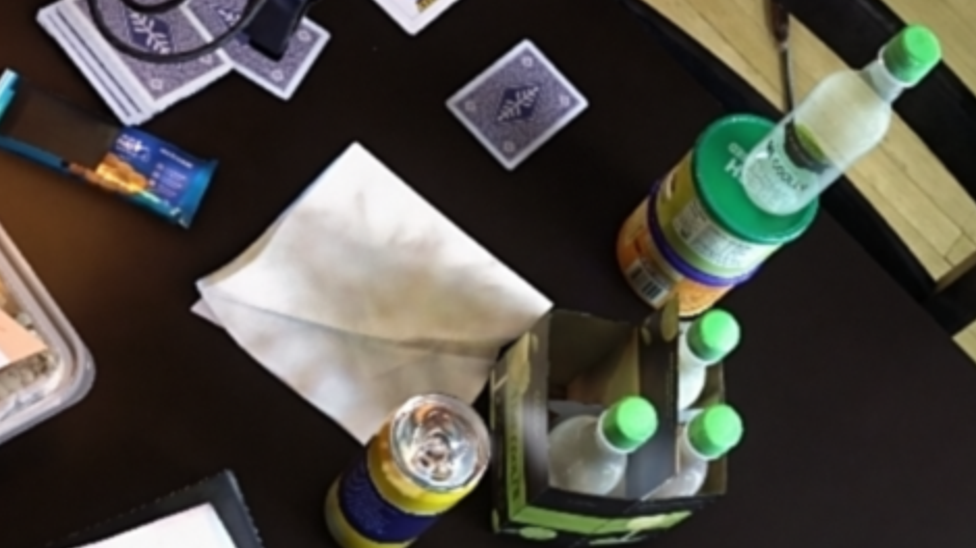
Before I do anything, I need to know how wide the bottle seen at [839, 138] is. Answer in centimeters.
4.6 centimetres
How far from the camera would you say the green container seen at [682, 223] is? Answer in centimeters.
That's 92.0 centimetres.
